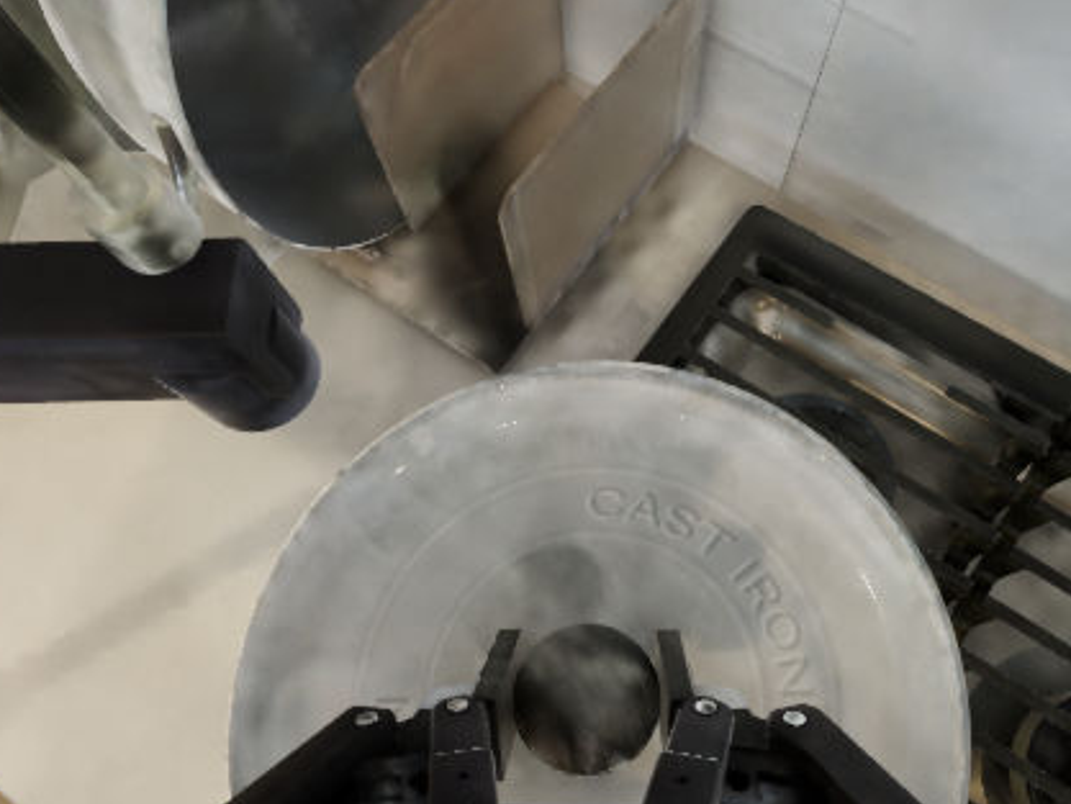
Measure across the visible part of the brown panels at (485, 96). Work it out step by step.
Physical span ≈ 18.0 cm
Edge pixels: (400, 28), (629, 211)
Span in the image = √((629 − 400)² + (211 − 28)²) = 293 px
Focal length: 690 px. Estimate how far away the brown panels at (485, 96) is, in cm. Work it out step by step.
Depth = focal length × physical span / span in the image = 690 × 18.0 / 293 = 42.4 cm
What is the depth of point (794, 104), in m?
0.454
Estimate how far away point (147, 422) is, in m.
0.473
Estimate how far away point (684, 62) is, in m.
0.452
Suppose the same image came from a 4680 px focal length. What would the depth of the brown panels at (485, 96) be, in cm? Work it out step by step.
Depth = focal length × physical span / span in the image = 4680 × 18.0 / 293 = 287.5 cm
